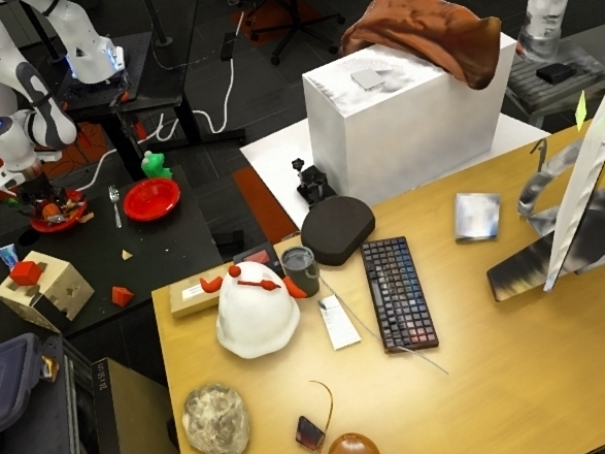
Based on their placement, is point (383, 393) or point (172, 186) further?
point (172, 186)

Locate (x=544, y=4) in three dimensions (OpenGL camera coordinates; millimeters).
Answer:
(960, 880, -1869)

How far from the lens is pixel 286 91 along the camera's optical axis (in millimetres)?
3163

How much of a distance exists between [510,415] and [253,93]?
8.747 feet

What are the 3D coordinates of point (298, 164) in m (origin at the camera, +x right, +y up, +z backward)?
(-0.013, 0.199, -1.534)

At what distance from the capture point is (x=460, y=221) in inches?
51.12

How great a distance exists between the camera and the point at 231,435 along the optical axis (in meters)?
1.031

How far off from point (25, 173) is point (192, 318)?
2.130 feet

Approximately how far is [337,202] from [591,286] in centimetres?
66.5

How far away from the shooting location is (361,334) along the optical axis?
1.156m

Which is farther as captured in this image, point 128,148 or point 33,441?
point 128,148

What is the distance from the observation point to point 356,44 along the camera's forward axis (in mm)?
1446

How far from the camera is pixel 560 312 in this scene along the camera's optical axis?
43.89 inches

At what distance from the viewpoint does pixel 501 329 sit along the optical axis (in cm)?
111.0

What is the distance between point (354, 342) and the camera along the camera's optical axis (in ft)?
3.739
